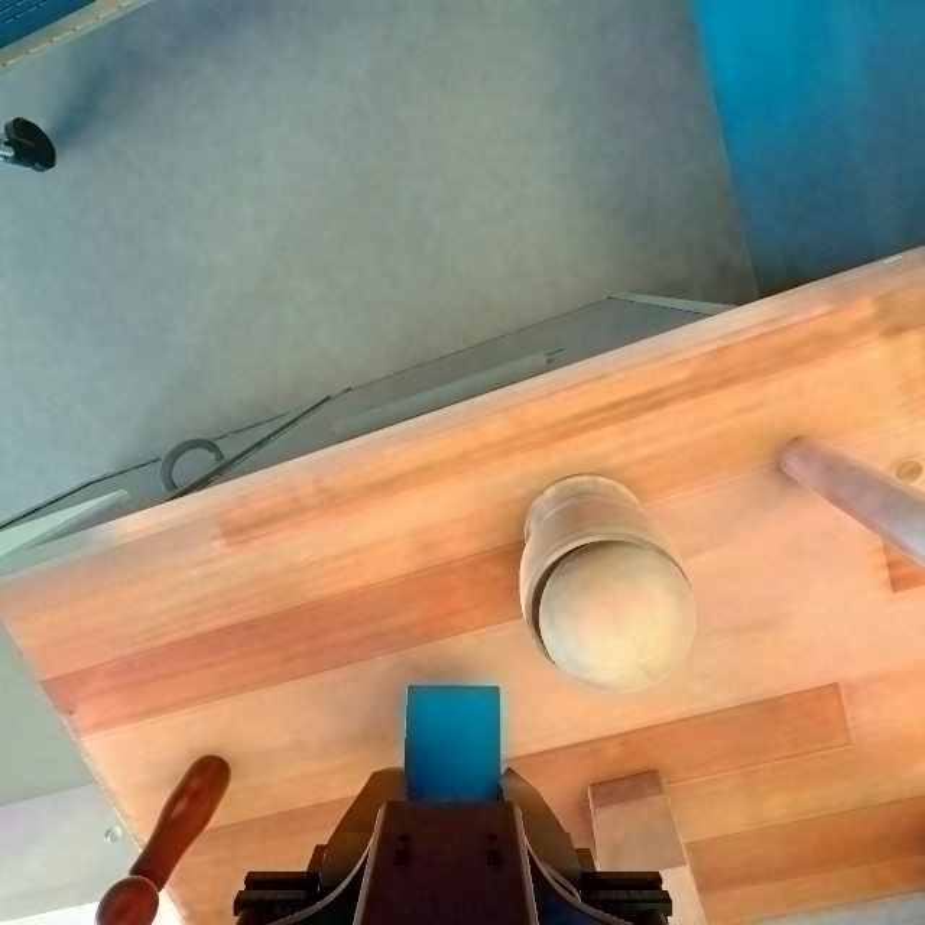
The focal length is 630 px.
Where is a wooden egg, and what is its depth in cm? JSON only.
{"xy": [623, 603], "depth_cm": 15.0}
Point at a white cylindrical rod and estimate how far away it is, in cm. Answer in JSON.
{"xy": [802, 455], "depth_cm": 19.6}
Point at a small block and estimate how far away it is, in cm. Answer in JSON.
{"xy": [652, 789], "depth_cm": 24.0}
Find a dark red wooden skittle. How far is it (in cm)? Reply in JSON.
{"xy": [136, 909], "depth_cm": 20.2}
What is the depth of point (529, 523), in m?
0.221
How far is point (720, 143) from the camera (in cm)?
66.1
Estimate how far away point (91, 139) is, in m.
0.710
